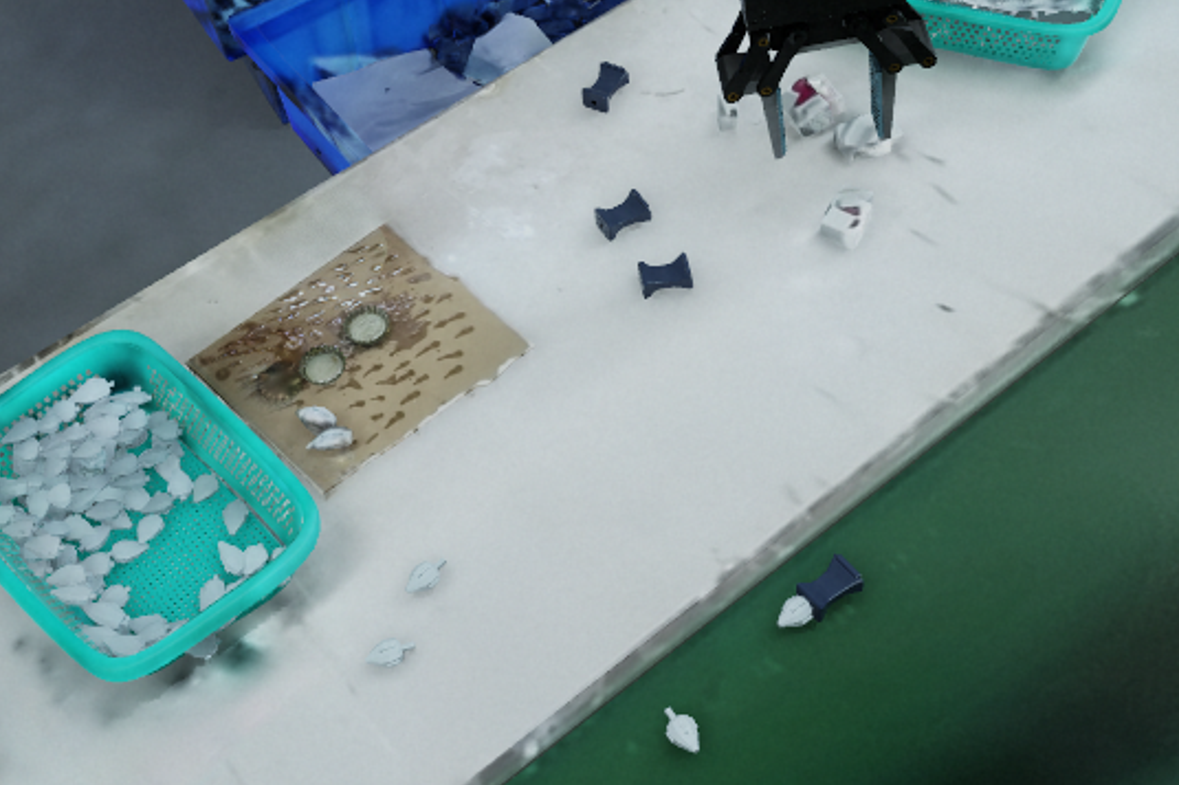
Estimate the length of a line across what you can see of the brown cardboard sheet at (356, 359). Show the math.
Actual size ≈ 17.3 cm
Opposite edges: (255, 430), (468, 281)
Size in the image = √((468 - 255)² + (430 - 281)²) = 260 px
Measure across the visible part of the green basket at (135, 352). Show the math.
Actual size ≈ 16.2 cm
Opposite edges: (14, 600), (230, 411)
Size in the image = √((230 - 14)² + (600 - 411)²) = 287 px
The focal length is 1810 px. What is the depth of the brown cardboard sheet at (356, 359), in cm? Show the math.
Depth = focal length × actual size / size in the image = 1810 × 17.3 / 260 = 120.4 cm
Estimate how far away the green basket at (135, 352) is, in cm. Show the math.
Depth = focal length × actual size / size in the image = 1810 × 16.2 / 287 = 102.2 cm
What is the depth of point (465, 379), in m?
1.15
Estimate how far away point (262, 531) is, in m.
1.09
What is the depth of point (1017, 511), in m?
1.07
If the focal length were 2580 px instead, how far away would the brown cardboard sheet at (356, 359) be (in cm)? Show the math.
Depth = focal length × actual size / size in the image = 2580 × 17.3 / 260 = 171.7 cm
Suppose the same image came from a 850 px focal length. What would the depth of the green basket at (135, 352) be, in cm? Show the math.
Depth = focal length × actual size / size in the image = 850 × 16.2 / 287 = 48.0 cm
